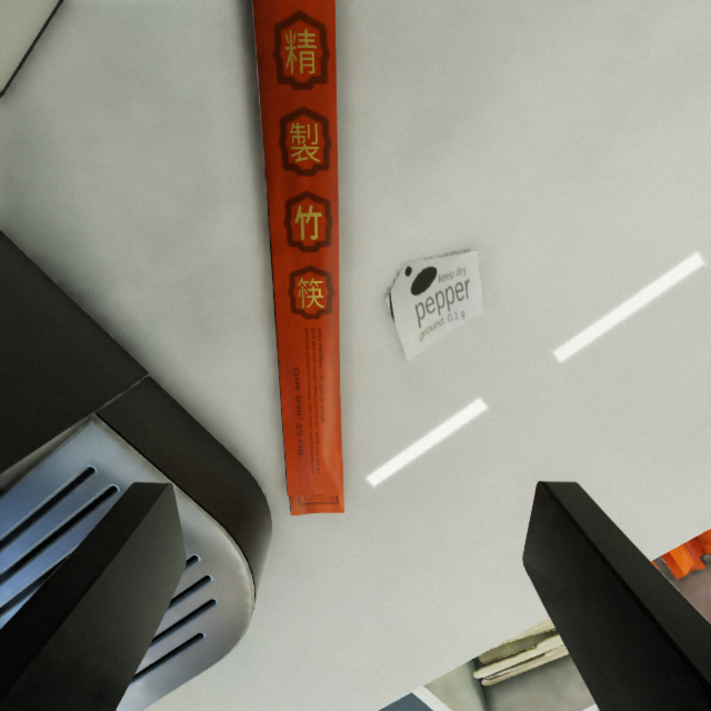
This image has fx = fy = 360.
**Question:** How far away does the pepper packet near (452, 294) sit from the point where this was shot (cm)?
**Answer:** 15.5

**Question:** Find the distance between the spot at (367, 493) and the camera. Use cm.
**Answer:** 18.8

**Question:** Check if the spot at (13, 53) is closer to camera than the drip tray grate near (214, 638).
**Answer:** Yes.

